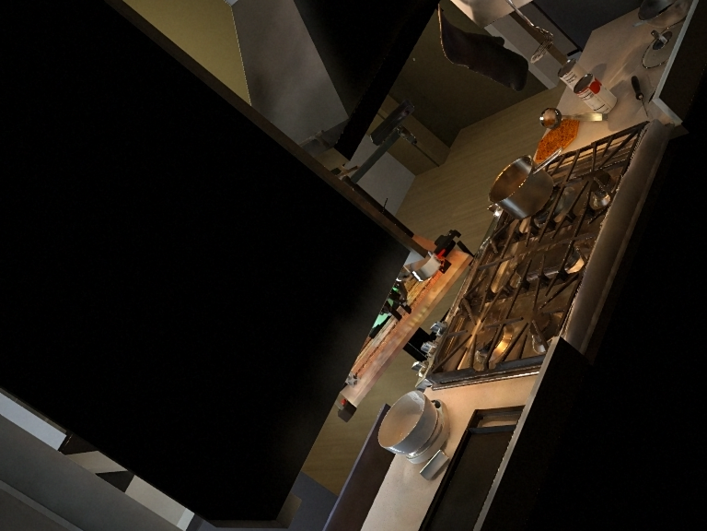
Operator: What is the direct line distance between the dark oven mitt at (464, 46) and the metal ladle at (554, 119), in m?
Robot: ~0.65 m
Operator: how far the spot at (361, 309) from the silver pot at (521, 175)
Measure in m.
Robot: approx 1.14 m
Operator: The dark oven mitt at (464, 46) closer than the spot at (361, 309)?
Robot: no
